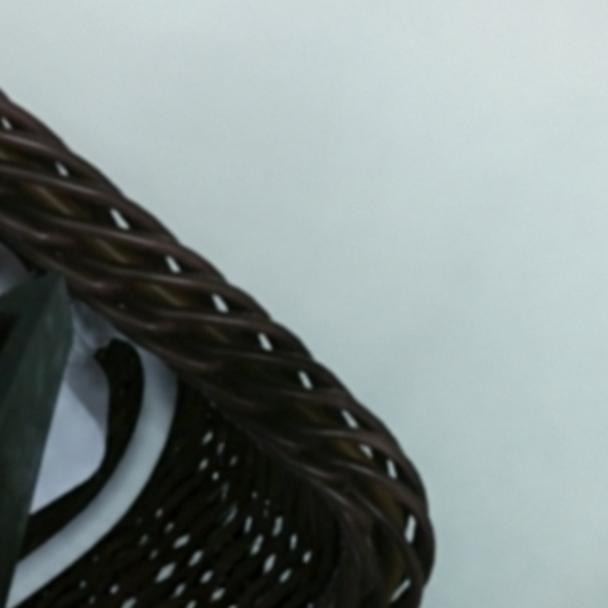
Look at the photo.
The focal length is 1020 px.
Input: Which has the larger depth value, the surface at column 0, row 423 or the surface at column 589, row 390? Return JSON.
Output: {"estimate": "surface at column 589, row 390"}
Input: Identify the one closer to the camera: the surface at column 201, row 337 or the surface at column 67, row 552. Return JSON.
Output: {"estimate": "surface at column 201, row 337"}
Input: What distance is the surface at column 34, row 37 from the camera at in cm? No need to be exact. Return JSON.
Output: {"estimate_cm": 25}
Input: What is the direct line distance between the surface at column 0, row 423 and the surface at column 34, row 37 in cm? No need to be exact. Return JSON.
Output: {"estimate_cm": 17}
Input: What's the z-distance of the surface at column 289, row 604 from the camera in cm? No need to be exact. Return JSON.
Output: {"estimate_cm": 21}
Input: Say the depth of the surface at column 417, row 594. Give it in cm. No need to be exact. Return JSON.
Output: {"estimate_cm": 20}
Input: Now find how far the surface at column 201, row 337 is from the surface at column 589, row 390. Give it in cm. No need to be exact. Return JSON.
Output: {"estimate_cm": 17}
Input: What's the spatial distance between the surface at column 67, row 552 and the surface at column 417, row 594 in cm? No need to be exact. Return JSON.
Output: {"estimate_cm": 7}
